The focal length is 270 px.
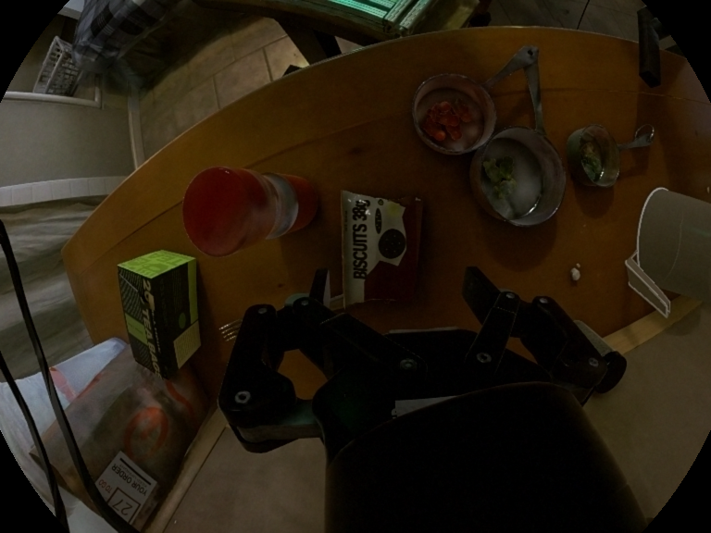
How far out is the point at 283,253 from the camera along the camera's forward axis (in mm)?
272

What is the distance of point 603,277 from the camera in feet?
0.730

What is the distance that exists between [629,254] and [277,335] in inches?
15.15

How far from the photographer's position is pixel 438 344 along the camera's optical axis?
94mm

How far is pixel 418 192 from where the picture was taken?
237 millimetres

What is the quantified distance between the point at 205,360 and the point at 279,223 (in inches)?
11.06

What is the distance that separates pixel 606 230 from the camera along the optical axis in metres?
0.209

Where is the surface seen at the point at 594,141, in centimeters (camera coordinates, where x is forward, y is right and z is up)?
(18.6, 25.9, 13.6)

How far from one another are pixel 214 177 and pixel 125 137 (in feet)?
5.758

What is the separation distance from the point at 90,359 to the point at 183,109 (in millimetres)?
1414

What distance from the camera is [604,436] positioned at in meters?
0.134

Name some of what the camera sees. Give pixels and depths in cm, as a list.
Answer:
- plastic pitcher (653, 246): 17.5 cm
- red container (301, 212): 20.9 cm
- small measuring cup (612, 157): 17.4 cm
- tea box (165, 334): 22.5 cm
- snack packet (384, 238): 22.0 cm

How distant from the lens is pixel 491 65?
19.0 cm

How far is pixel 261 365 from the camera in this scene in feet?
0.265

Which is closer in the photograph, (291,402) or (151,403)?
(291,402)

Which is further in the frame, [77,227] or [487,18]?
[77,227]

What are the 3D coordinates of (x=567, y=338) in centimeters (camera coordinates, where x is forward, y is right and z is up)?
(8.5, 8.9, -3.0)
